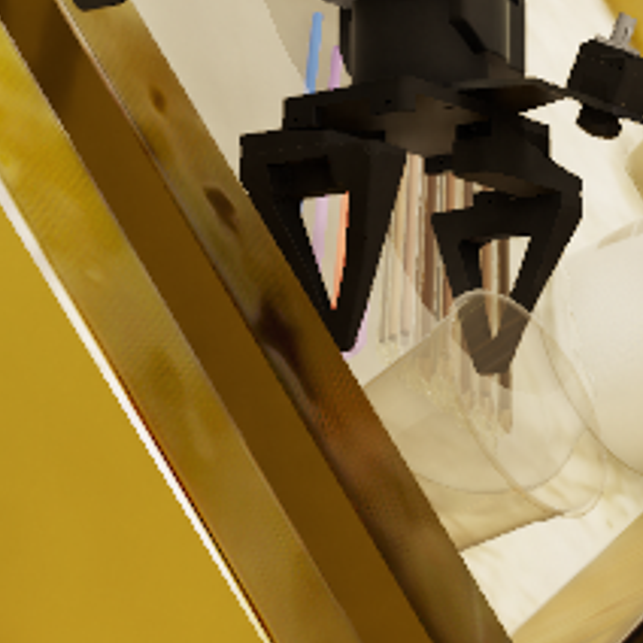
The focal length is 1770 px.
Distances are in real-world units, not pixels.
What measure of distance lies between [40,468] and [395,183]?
0.616 feet

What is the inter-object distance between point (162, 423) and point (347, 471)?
75 mm

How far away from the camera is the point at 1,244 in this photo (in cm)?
51.3

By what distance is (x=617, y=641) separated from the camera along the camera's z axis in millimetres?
646

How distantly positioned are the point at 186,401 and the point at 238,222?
0.08m

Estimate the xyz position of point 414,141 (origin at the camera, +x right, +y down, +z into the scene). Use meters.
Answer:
(0.039, -0.075, 0.736)

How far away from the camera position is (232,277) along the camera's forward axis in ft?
1.87

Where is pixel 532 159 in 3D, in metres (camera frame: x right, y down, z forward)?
(0.086, -0.066, 0.718)

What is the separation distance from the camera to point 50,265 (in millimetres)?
512

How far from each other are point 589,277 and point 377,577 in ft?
1.43

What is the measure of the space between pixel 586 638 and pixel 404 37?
9.63 inches

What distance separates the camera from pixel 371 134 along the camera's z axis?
71.0 centimetres

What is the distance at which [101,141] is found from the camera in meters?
0.58

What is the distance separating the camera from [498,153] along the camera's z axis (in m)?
0.69

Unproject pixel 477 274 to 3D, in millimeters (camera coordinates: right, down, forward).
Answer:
(67, -20, 760)

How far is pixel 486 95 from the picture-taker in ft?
2.23

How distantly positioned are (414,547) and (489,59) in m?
0.22

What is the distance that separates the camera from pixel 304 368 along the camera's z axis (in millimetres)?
575
